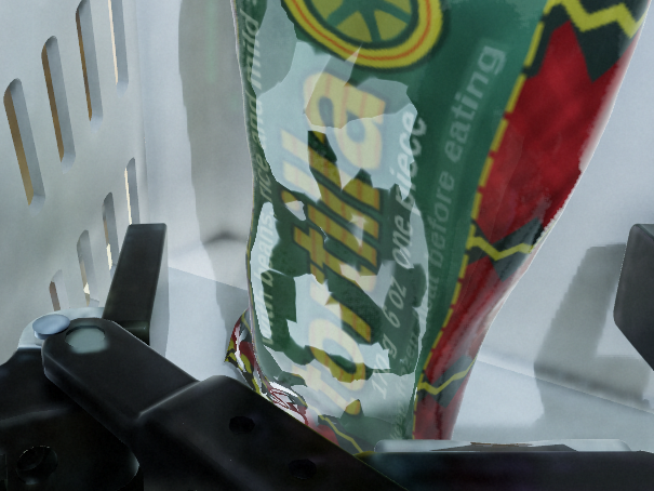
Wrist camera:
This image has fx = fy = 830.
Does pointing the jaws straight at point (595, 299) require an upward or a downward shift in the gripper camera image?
down
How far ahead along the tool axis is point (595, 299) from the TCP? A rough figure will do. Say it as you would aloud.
one centimetre
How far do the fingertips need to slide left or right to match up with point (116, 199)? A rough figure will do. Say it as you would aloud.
six centimetres to the left
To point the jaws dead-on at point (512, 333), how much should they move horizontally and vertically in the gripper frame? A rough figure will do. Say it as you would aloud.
four centimetres to the right, four centimetres down
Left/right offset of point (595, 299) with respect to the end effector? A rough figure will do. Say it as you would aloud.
five centimetres to the right
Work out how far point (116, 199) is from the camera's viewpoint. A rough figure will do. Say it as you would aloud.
eighteen centimetres
